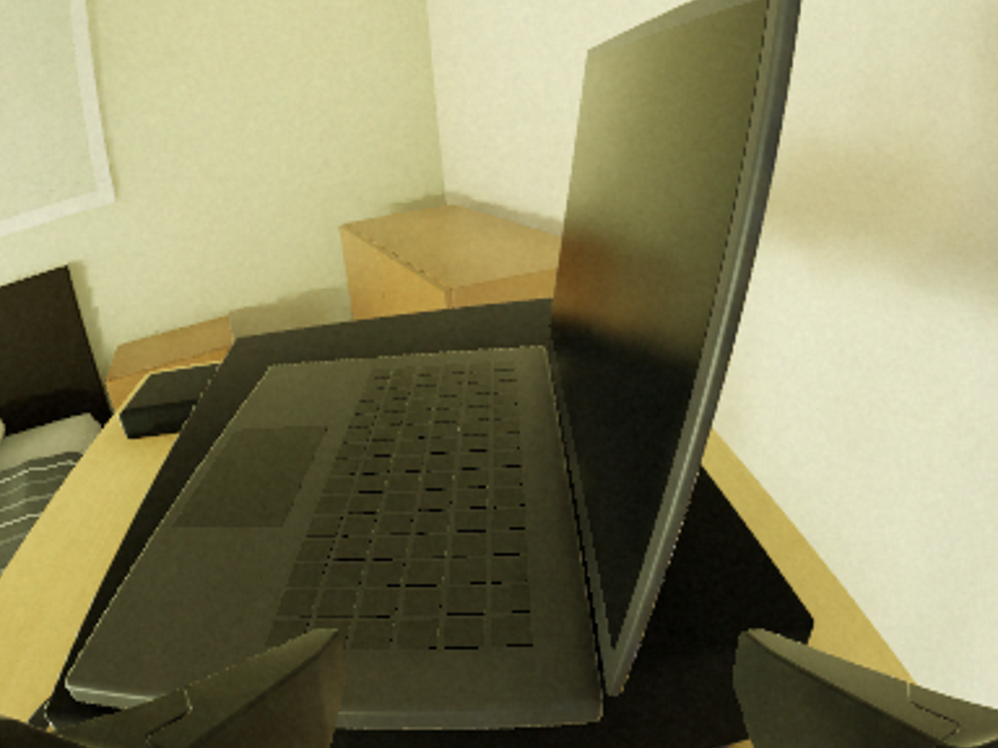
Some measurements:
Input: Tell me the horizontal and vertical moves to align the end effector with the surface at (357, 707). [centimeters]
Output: I'd say 6.0 centimeters to the left and 8.1 centimeters down.
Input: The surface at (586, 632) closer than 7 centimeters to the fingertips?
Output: no
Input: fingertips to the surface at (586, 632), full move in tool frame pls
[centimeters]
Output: In the end effector's own frame, reaching the surface at (586, 632) takes a move of 2.7 centimeters to the right, 6.4 centimeters down and 13.6 centimeters forward.
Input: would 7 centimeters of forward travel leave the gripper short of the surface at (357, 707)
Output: yes
